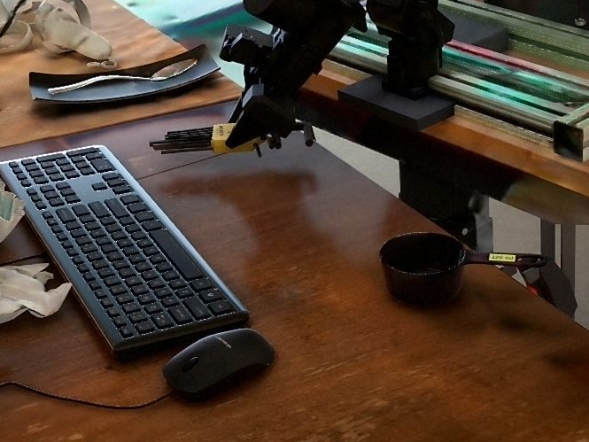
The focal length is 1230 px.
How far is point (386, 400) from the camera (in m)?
1.047
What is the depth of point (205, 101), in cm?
166.5
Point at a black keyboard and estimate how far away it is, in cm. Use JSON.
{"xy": [104, 211], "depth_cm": 136.7}
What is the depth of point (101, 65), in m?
1.794
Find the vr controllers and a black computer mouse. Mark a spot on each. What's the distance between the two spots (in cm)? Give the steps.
Vr controllers: pixel (51, 34), depth ≈ 184.0 cm
Black computer mouse: pixel (241, 363), depth ≈ 107.8 cm
Gap across the image ≈ 43.9 cm
Depth gap = 184.0 − 107.8 = 76.2 cm
Straight-line distance = √(gap across the image² + depth gap²) = √(43.9² + 76.2²) = 87.9 cm
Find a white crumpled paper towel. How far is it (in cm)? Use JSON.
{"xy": [10, 284], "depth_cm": 123.6}
